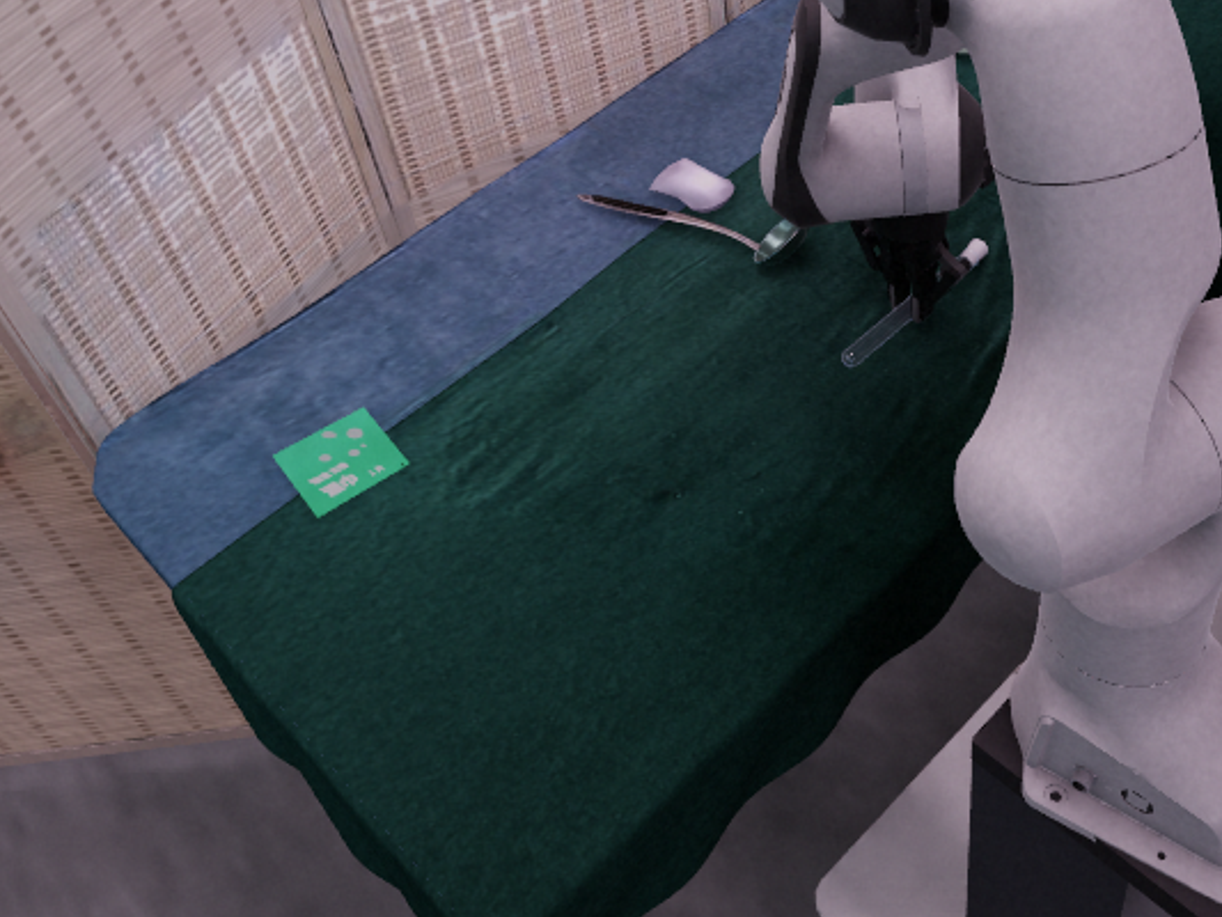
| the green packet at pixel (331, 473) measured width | 0.10 m. |
